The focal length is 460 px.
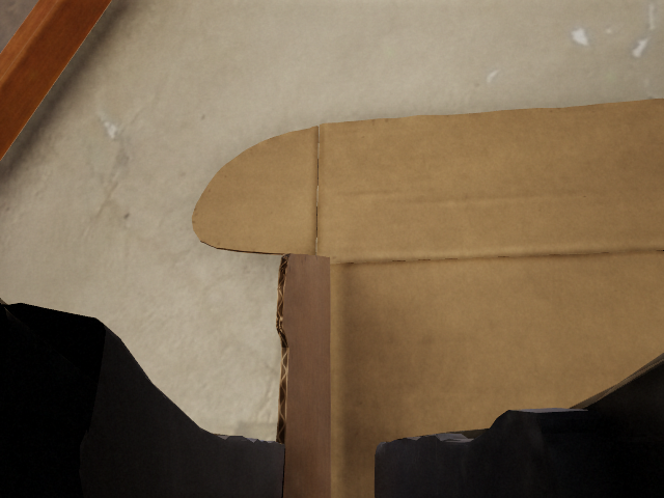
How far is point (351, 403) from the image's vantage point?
118 millimetres

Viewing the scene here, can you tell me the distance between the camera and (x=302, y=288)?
88 millimetres

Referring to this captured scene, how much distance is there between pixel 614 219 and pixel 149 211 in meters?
0.161

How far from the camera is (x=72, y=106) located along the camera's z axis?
197mm

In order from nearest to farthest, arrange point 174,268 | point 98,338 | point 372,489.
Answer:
point 98,338, point 372,489, point 174,268

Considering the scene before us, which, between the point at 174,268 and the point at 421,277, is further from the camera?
the point at 174,268

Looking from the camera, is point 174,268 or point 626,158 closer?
point 626,158

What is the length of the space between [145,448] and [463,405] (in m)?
0.108

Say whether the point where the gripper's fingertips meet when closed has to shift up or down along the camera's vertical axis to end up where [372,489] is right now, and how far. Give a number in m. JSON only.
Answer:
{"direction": "down", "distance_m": 0.025}

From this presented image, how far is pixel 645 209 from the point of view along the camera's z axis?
12.8 centimetres

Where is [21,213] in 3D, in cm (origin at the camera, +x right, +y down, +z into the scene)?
(-12.7, -1.5, 18.7)

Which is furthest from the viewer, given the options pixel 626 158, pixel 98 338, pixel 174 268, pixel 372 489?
pixel 174 268

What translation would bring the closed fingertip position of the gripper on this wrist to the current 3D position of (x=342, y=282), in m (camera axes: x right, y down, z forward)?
(0.003, -0.023, 0.048)

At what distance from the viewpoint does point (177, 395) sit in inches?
6.44

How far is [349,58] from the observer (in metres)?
0.188

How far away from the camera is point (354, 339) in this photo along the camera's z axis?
0.408 ft

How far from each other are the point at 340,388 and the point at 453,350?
0.031 meters

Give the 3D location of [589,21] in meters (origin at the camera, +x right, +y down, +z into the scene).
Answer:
(0.102, -0.090, 0.180)

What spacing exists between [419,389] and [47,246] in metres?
0.156

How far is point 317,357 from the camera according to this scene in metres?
0.099

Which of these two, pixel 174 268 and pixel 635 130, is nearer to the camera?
pixel 635 130

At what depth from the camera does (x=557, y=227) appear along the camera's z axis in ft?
0.423

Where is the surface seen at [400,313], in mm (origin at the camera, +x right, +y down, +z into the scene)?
(19, 18, 125)

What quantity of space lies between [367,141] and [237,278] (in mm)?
70

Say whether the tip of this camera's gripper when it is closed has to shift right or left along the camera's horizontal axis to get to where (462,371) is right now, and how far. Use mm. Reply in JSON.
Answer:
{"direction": "right", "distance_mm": 33}

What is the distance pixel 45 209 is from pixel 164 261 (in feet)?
0.190

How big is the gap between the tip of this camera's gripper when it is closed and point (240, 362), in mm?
88
